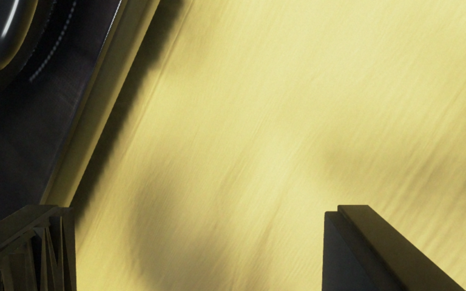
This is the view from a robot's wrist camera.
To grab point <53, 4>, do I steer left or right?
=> Looks like left.
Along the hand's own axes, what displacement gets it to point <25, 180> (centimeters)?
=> The fingertips will meet point <25, 180> after a gripper-frame move of 13.2 cm left, 2.8 cm down and 19.3 cm forward.
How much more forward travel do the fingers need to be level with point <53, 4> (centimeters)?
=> Around 16.7 cm forward.
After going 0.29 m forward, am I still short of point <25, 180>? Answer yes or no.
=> no
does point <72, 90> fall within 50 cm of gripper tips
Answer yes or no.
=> yes
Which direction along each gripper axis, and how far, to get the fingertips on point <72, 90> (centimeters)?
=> You'd move 9.1 cm left, 3.2 cm up and 17.8 cm forward.
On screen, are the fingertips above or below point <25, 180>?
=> In the photo, the fingertips are below point <25, 180>.
